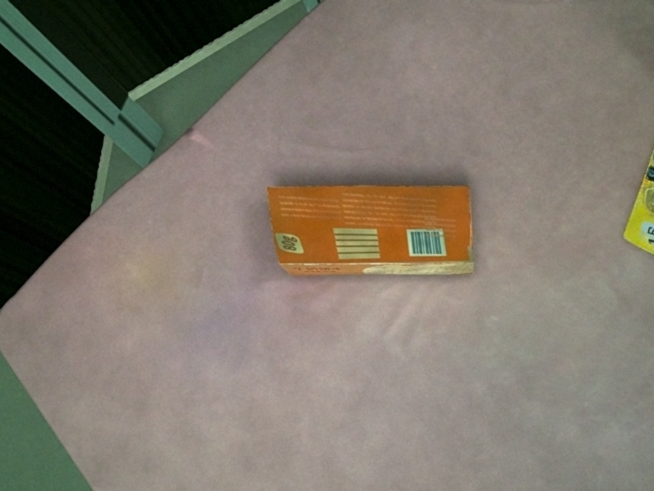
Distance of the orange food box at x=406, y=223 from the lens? Approx. 102.9 centimetres
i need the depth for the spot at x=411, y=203 Approx. 103.3 centimetres
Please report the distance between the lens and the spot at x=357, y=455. Approx. 103.4 centimetres
